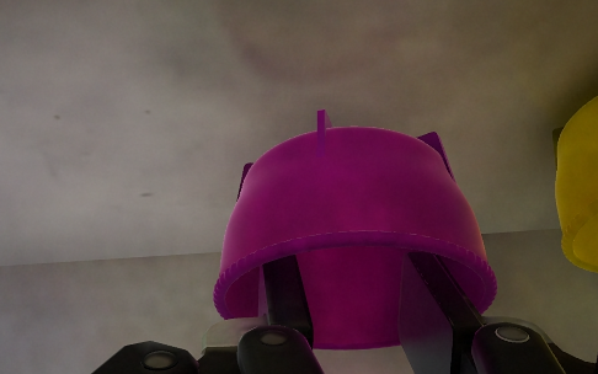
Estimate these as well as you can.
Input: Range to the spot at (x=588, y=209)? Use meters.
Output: 0.180 meters
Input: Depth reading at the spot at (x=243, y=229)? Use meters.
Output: 0.155 meters
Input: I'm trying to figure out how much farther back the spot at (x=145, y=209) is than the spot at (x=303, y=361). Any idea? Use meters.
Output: 0.112 meters
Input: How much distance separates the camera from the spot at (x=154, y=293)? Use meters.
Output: 0.251 meters
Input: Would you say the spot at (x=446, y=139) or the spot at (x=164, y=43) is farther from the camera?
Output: the spot at (x=446, y=139)
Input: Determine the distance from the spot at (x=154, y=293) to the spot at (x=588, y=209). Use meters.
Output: 0.137 meters
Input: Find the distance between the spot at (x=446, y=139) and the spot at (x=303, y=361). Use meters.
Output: 0.110 meters
